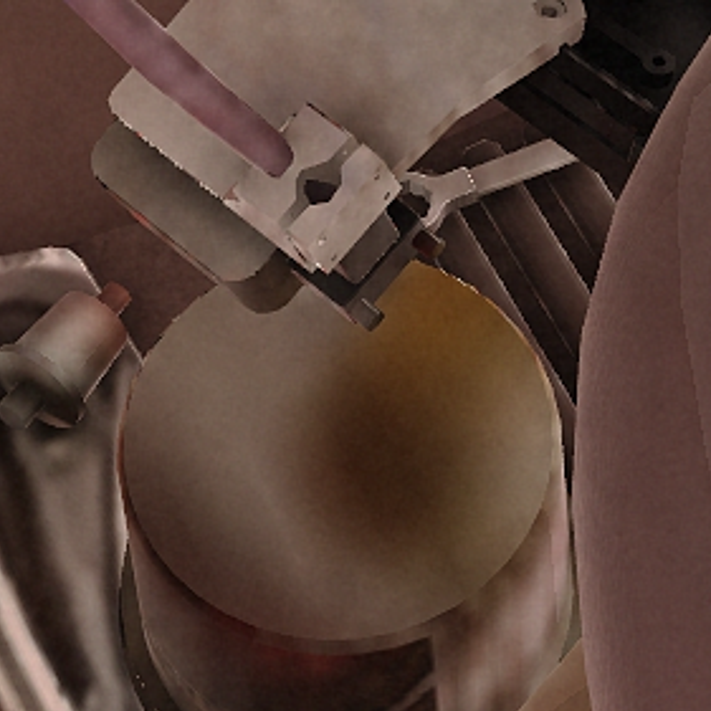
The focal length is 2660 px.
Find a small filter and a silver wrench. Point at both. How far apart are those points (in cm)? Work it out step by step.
Small filter: pixel (51, 355), depth ≈ 73.1 cm
Silver wrench: pixel (552, 158), depth ≈ 75.4 cm
Difference in the image plane ≈ 15.3 cm
Depth difference = 75.4 - 73.1 = 2.3 cm
Total distance = sqrt(difference in the image plane^2 + depth difference^2) = sqrt(15.3^2 + 2.3^2) = 15.5 cm
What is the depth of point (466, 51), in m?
0.468
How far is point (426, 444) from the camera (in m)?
0.607
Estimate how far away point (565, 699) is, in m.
0.374
